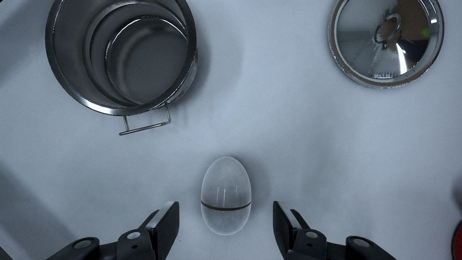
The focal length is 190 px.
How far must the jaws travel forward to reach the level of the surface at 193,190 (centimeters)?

4 cm.

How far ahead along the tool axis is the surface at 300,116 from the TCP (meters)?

0.04 m.

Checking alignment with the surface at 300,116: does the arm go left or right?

Right.

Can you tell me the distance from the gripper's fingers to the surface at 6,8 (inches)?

9 in.

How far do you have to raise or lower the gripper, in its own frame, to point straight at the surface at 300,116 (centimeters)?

Up by 7 cm.

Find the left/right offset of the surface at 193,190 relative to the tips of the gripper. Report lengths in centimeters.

Left by 3 cm.

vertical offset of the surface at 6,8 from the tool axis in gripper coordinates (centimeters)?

Up by 15 cm.

